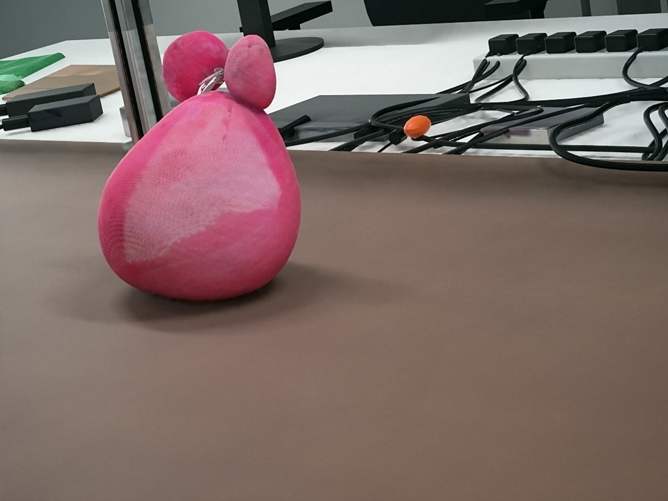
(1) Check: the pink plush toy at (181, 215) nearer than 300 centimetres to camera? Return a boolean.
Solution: True
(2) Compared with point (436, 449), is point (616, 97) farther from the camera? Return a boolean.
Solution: True
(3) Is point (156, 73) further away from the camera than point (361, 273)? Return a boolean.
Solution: True
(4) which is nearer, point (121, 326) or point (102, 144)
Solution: Point (121, 326)
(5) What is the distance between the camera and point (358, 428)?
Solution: 89.7 centimetres
